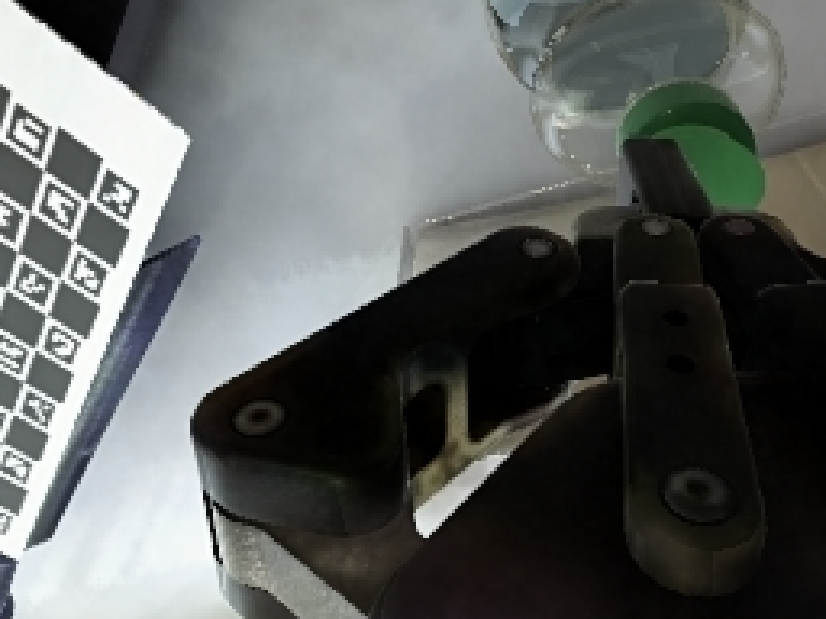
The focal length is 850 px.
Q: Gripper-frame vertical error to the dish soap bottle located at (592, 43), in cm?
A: 1.4 cm up
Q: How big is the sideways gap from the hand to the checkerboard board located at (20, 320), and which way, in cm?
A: 23.7 cm to the left
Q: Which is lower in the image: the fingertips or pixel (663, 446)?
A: Pixel (663, 446)
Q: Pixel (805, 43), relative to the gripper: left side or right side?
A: Right
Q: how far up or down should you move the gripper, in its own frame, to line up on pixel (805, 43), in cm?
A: 4.2 cm down
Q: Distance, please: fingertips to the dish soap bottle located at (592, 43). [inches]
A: 1.9 in
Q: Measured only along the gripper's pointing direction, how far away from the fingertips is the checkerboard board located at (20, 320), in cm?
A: 15.6 cm
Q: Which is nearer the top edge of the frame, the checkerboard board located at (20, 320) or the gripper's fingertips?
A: The gripper's fingertips
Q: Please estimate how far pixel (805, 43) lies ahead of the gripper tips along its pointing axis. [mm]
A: 238 mm
